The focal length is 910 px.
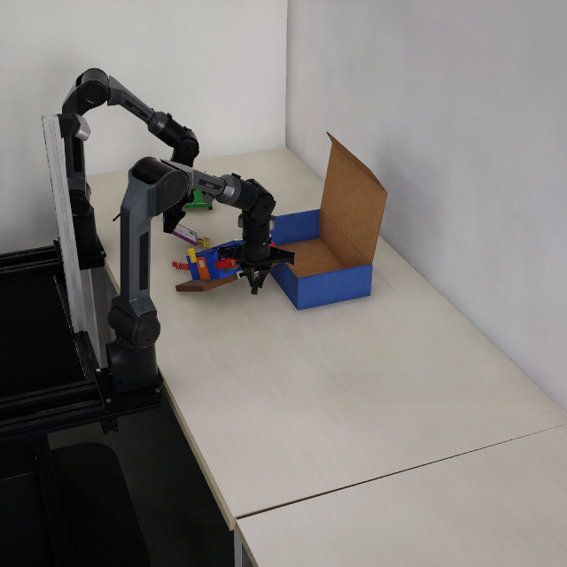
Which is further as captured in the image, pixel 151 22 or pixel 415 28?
pixel 151 22

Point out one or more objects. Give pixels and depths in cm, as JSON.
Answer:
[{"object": "box", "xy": [346, 205], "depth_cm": 217.8}]

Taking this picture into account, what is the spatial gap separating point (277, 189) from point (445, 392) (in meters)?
0.99

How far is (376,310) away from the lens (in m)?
2.07

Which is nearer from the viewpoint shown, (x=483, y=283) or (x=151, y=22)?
(x=483, y=283)

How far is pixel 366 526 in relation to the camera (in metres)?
1.51

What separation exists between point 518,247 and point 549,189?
16.5 centimetres

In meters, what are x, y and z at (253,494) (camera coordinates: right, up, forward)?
(-0.051, -0.364, 1.571)

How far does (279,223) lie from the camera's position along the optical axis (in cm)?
228.7

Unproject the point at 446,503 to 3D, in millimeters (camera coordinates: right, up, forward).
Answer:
(278, -376, 1558)

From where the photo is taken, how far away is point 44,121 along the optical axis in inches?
69.39

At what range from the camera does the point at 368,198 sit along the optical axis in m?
2.08

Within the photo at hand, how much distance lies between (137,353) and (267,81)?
4.177 ft

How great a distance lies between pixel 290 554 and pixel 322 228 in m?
1.04

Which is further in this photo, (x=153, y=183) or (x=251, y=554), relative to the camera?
(x=153, y=183)

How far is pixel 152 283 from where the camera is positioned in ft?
7.08

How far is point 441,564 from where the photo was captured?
1.44 metres

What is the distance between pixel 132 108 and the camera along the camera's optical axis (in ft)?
6.89
